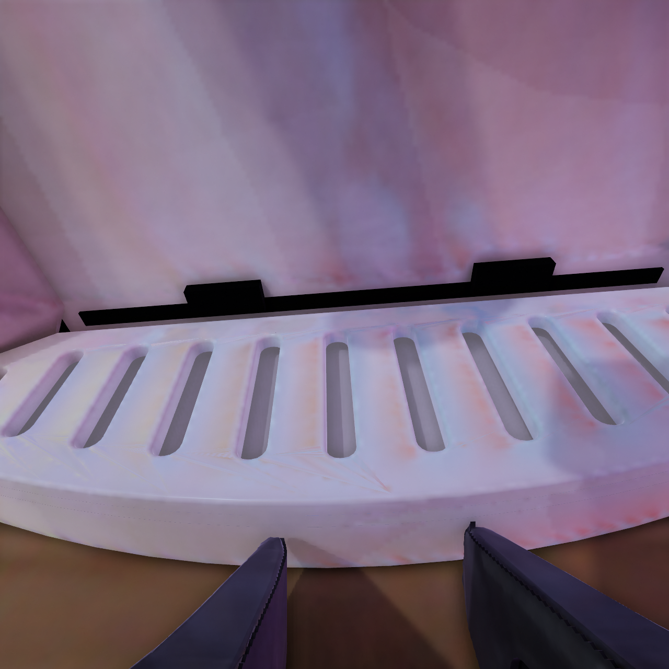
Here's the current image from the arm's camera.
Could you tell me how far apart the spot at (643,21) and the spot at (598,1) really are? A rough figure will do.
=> 1 cm
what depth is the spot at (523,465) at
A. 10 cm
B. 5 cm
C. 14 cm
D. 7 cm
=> D
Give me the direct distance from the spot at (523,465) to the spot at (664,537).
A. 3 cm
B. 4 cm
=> B
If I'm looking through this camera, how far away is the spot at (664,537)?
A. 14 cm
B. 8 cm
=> B
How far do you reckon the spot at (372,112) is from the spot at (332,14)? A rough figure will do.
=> 2 cm
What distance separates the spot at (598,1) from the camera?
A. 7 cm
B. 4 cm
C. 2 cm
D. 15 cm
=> A
